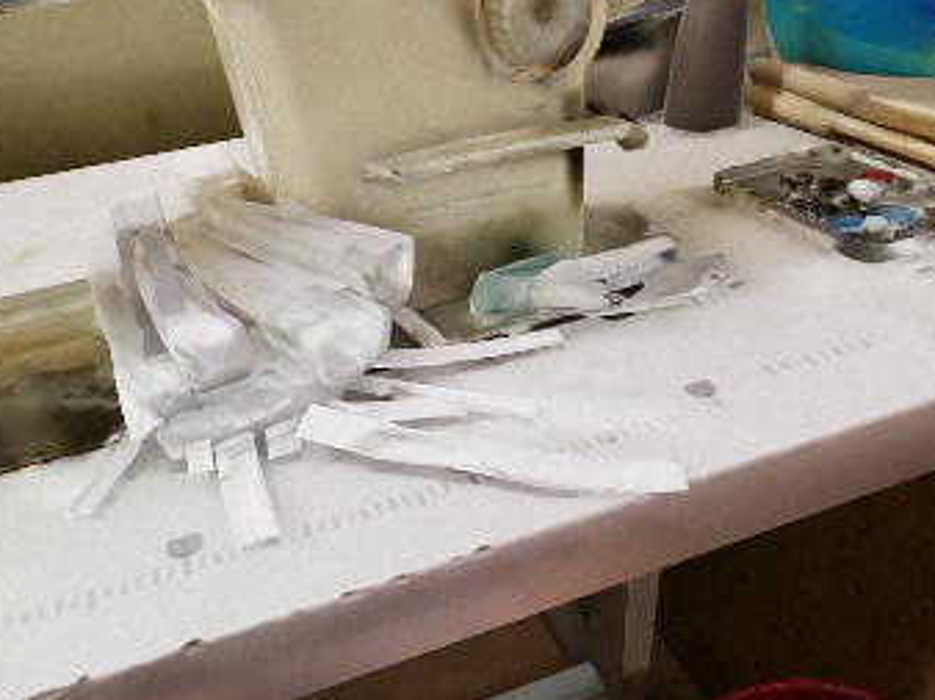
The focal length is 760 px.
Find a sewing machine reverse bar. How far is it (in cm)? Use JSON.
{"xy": [562, 134], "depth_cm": 32.2}
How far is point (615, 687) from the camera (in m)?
0.92
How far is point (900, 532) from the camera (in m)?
0.61
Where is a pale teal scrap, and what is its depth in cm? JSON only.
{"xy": [496, 286], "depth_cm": 34.8}
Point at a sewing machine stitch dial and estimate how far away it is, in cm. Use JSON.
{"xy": [518, 4], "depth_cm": 28.7}
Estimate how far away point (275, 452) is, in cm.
28.9
